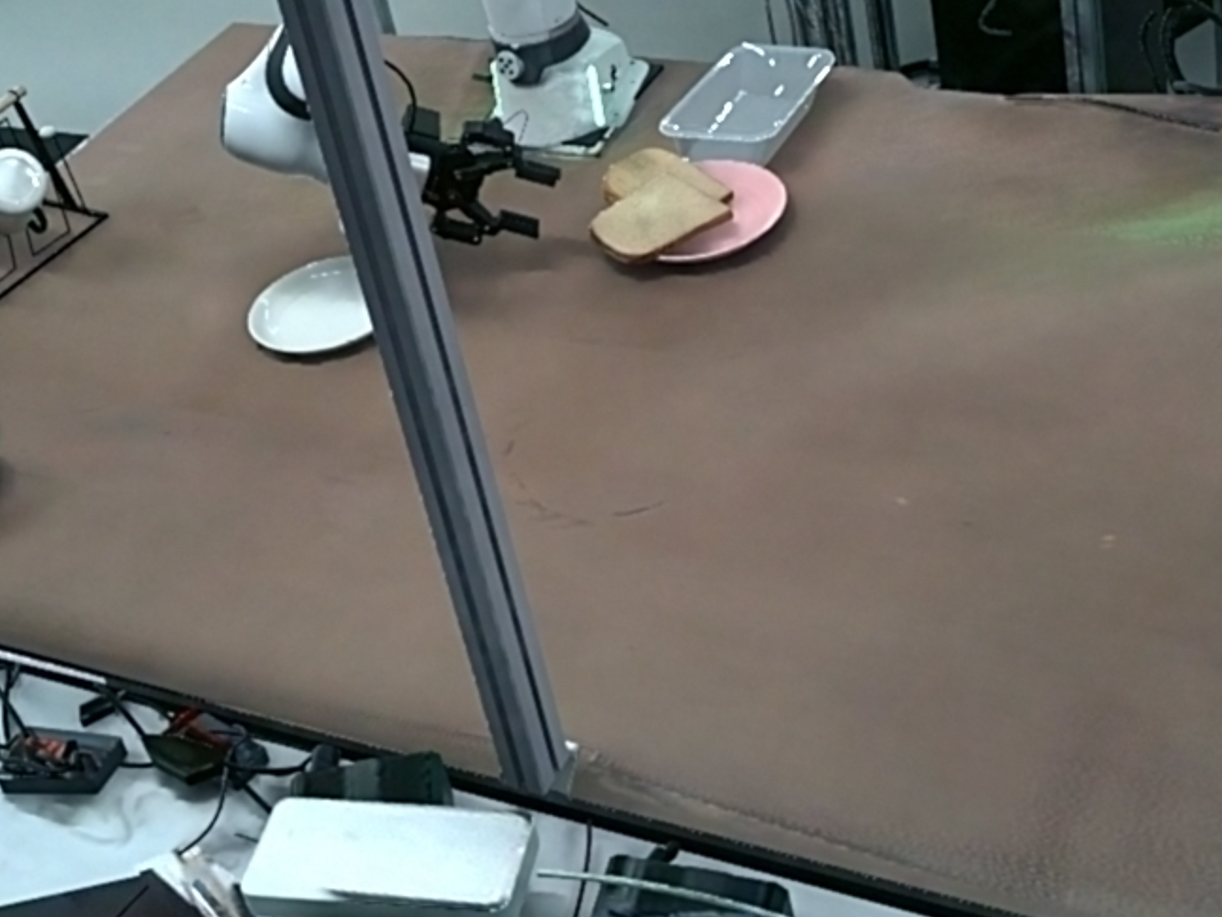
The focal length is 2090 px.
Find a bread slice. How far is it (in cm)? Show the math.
Position in the image: (636, 233)
Edges: (601, 247), (705, 192)
Size in pixels = sqrt((705 - 601)^2 + (247 - 192)^2) = 118 px
Actual size ≈ 14.1 cm
Depth = focal length * actual size / size in pixels = 2090 * 14.1 / 118 = 249.7 cm
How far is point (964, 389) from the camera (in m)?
2.067
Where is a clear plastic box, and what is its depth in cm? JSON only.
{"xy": [715, 146], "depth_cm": 246.7}
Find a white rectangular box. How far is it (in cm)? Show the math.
Position in the image: (481, 859)
Edges: (254, 854), (531, 873)
Size in pixels = sqrt((531 - 254)^2 + (873 - 854)^2) = 278 px
Actual size ≈ 22.4 cm
Depth = focal length * actual size / size in pixels = 2090 * 22.4 / 278 = 168.4 cm
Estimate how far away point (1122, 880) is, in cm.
154.7
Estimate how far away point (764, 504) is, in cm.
197.8
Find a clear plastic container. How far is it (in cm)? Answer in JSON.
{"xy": [736, 91], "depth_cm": 252.1}
